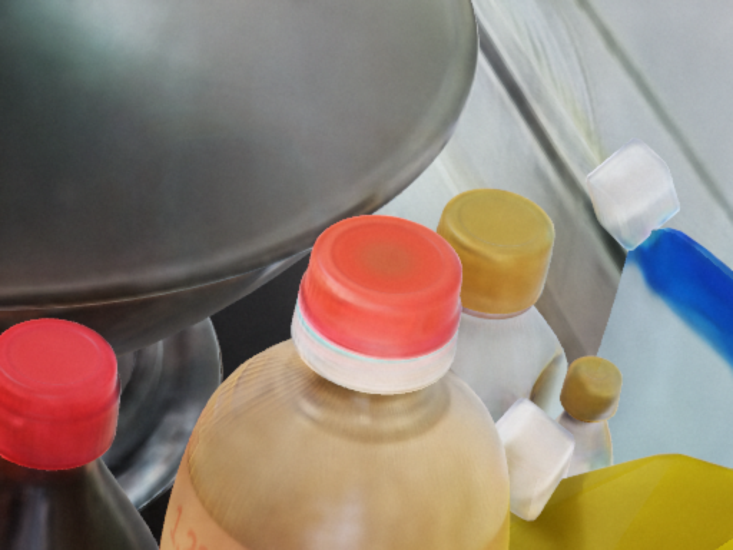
### Tell me: pixel (146, 340) or pixel (622, 499), which is nearer the camera?
Pixel (622, 499)

### Which is further into the scene, pixel (315, 477) or pixel (176, 265)?
Pixel (176, 265)

### Estimate how far from the lens pixel (234, 229) is.
76.2 centimetres

### What's the camera's distance to pixel (682, 494)?
65.4 centimetres

### I'm wondering how far pixel (315, 477) is from pixel (234, 229).
18.5 centimetres

